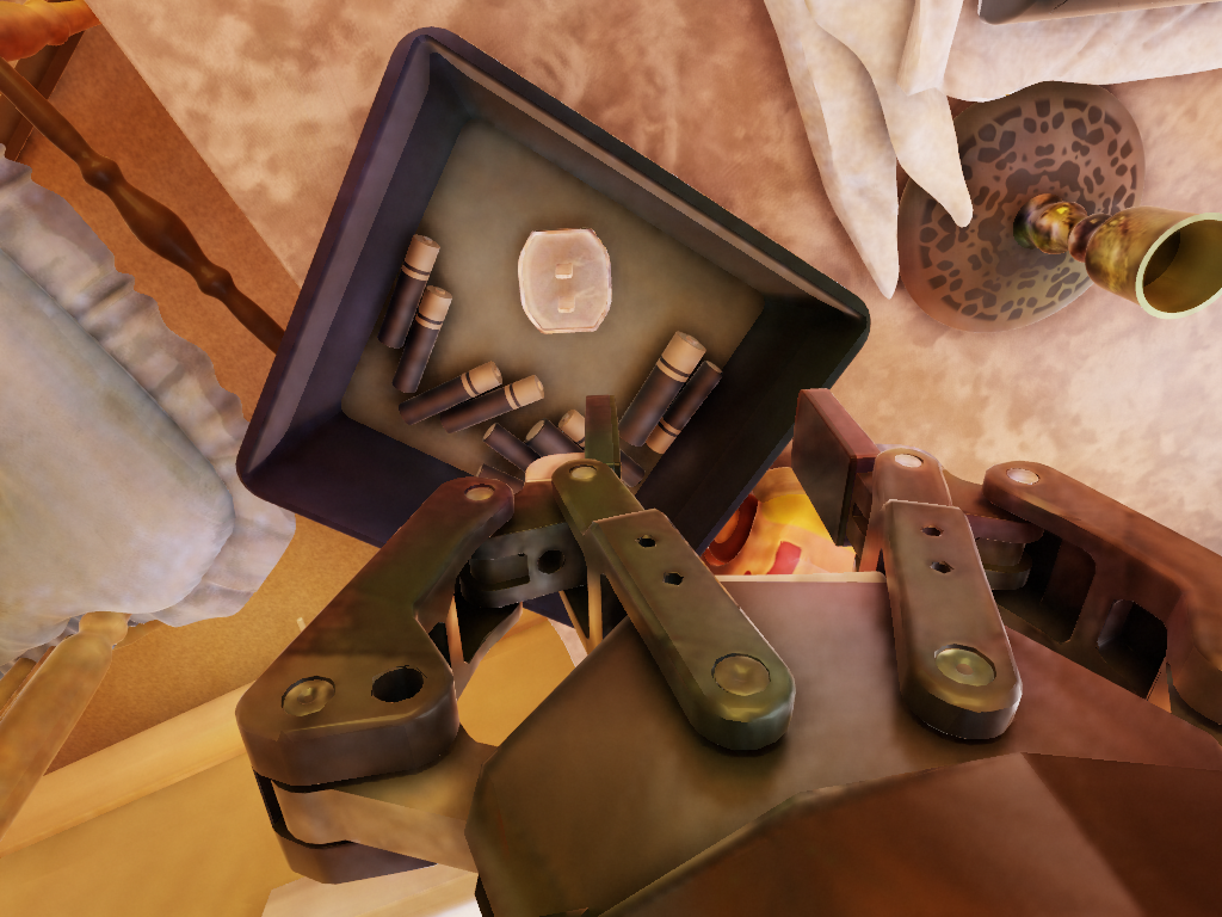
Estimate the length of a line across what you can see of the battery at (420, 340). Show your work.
Real span ~ 4.5 cm
Edge pixels: (401, 391), (441, 287)
Apparent span = sqrt((441 - 401)**2 + (391 - 287)**2) = 111 px
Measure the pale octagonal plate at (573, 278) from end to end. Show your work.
Real span ~ 4.0 cm
Edge pixels: (562, 228), (567, 331)
Apparent span = sqrt((567 - 562)**2 + (331 - 228)**2) = 103 px
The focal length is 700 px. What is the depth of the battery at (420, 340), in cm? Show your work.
Depth = focal length * real span / apparent span = 700 * 4.5 / 111 = 28.4 cm
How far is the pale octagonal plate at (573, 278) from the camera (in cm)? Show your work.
Depth = focal length * real span / apparent span = 700 * 4.0 / 103 = 27.2 cm
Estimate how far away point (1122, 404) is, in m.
0.314
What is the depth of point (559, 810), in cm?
6.8
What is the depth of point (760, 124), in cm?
25.2
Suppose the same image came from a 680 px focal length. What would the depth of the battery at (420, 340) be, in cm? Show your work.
Depth = focal length * real span / apparent span = 680 * 4.5 / 111 = 27.6 cm
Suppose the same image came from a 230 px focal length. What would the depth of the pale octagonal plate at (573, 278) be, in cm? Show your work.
Depth = focal length * real span / apparent span = 230 * 4.0 / 103 = 8.9 cm
